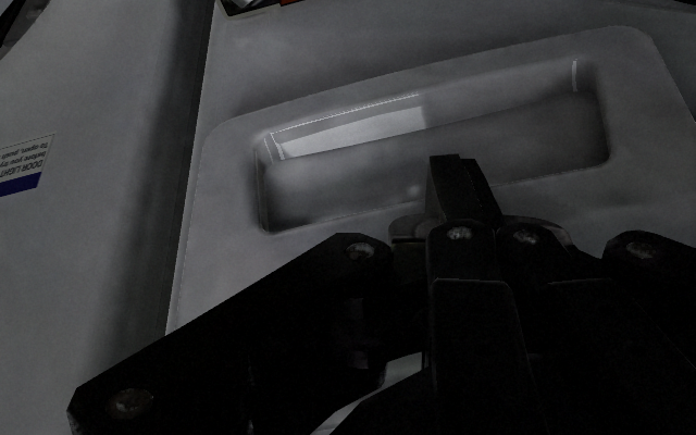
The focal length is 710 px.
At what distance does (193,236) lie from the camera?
0.201 metres

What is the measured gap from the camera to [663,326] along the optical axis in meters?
0.130

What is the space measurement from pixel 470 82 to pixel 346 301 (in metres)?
0.111

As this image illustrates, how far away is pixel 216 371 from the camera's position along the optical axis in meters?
0.092

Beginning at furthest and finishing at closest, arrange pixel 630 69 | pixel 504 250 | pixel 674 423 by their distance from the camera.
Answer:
pixel 630 69 → pixel 504 250 → pixel 674 423

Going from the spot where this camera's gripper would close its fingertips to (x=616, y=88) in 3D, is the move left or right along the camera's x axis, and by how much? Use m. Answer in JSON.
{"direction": "right", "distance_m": 0.048}

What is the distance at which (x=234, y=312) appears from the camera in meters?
0.104

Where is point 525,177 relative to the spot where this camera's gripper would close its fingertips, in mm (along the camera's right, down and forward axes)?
(24, -5, 20)

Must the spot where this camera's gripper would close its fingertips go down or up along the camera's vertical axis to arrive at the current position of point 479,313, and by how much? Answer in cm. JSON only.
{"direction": "down", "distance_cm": 1.9}

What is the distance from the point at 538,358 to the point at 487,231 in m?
0.031

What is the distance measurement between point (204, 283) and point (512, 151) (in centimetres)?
9.3

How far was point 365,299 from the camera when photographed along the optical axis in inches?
4.66

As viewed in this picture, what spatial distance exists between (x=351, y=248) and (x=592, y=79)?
0.116 metres

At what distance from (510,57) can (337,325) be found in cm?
11.7

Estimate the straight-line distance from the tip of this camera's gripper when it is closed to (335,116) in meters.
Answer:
0.058

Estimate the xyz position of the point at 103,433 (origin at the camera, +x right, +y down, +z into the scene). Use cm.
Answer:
(-2.9, 2.5, 8.3)

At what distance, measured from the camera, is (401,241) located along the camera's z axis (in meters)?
0.135

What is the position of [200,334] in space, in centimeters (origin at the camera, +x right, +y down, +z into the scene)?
(-2.1, 1.6, 9.9)

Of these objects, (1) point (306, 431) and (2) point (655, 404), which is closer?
(2) point (655, 404)

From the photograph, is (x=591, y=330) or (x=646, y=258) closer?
(x=591, y=330)

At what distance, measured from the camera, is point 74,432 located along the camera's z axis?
0.088 meters

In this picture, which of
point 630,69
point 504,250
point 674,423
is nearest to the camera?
point 674,423

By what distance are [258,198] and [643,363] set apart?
0.133 m

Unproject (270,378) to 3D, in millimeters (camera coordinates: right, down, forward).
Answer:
(-12, 25, 111)

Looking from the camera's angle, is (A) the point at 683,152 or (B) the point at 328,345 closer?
(B) the point at 328,345

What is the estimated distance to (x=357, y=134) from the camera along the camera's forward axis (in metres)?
0.218

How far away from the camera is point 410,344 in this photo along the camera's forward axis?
12.6cm
